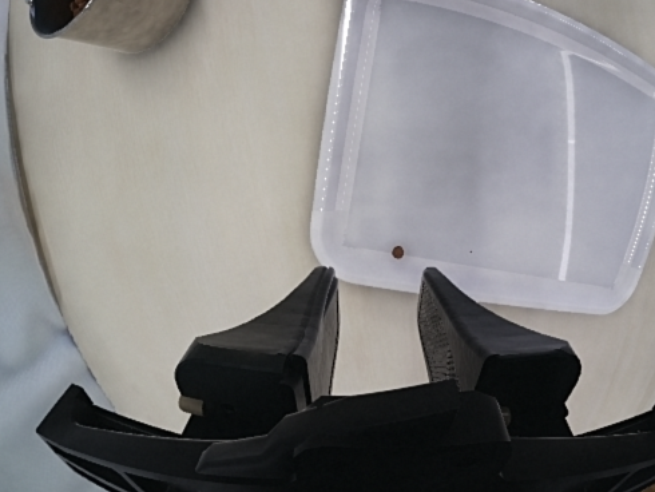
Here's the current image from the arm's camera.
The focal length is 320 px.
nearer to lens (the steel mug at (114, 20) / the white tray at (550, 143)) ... the steel mug
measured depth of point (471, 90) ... 15.5 centimeters
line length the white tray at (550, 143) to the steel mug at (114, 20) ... 26.4 centimeters
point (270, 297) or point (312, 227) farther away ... point (270, 297)
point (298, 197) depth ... 19.4 centimeters
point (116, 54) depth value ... 17.2 centimeters
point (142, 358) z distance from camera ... 26.6 centimeters
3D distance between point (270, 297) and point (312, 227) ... 6.6 centimeters
